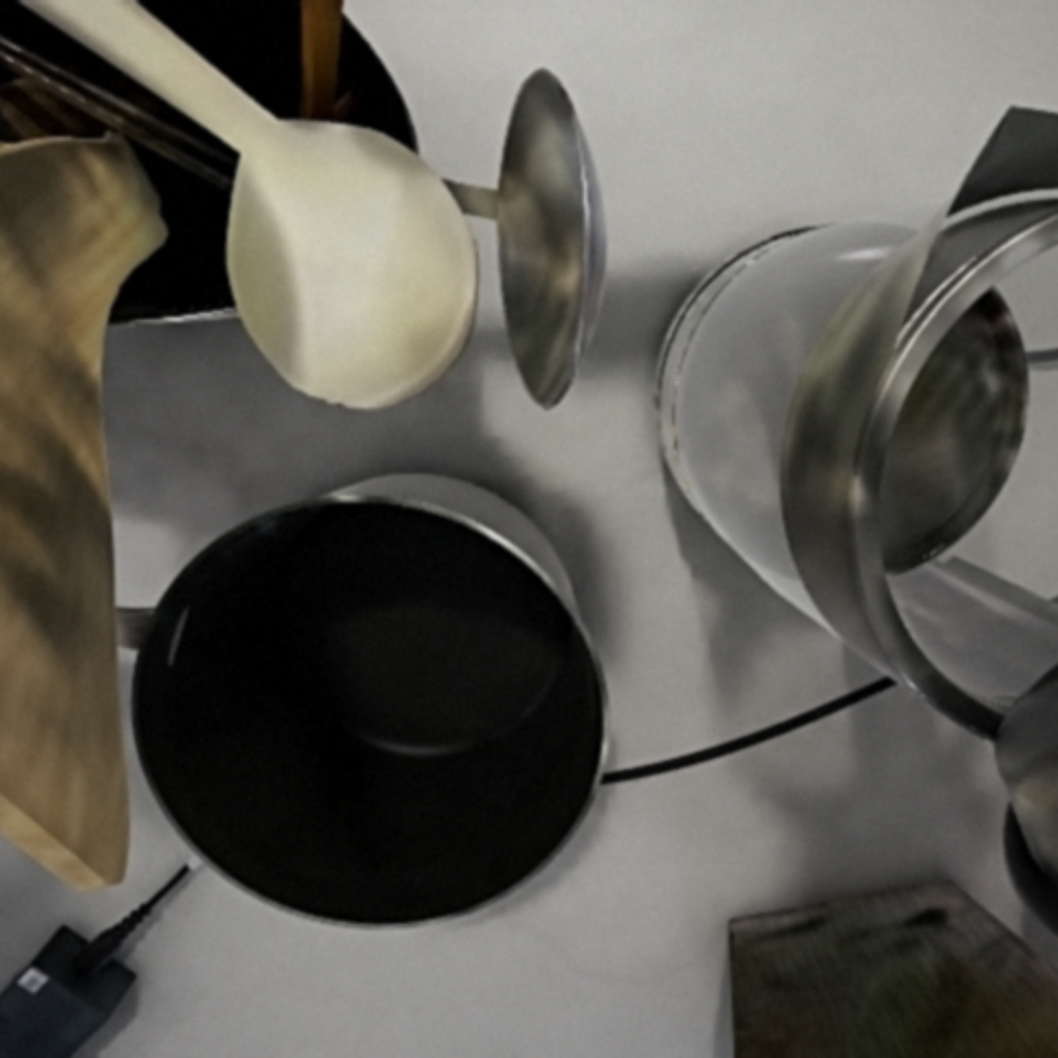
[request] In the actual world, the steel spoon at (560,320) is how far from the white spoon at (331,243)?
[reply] ~0.083 m
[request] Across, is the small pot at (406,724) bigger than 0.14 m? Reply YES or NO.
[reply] YES
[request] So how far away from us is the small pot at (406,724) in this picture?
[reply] ~0.416 m
